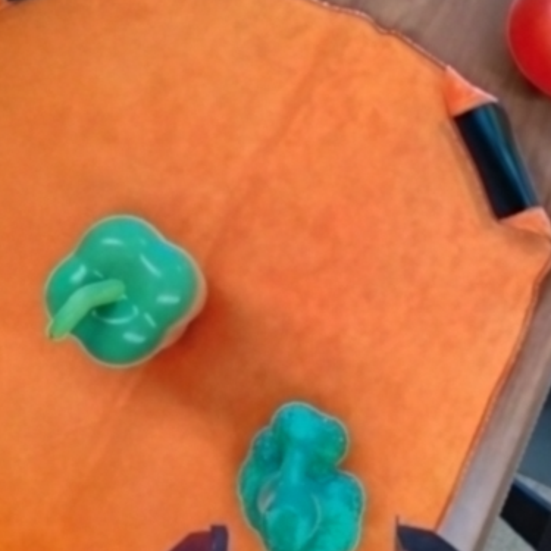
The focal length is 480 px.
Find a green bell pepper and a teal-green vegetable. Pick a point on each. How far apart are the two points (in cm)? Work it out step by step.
Green bell pepper: at (143, 284), depth ≈ 15.0 cm
Teal-green vegetable: at (291, 467), depth ≈ 16.3 cm
Offset in the image plane ≈ 7.8 cm
Depth offset = 16.3 - 15.0 = 1.3 cm
Total distance = √(offset in the image plane² + depth offset²) = √(7.8² + 1.3²) = 7.9 cm
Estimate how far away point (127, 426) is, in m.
0.20
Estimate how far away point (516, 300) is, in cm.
20.3
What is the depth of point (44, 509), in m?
0.19
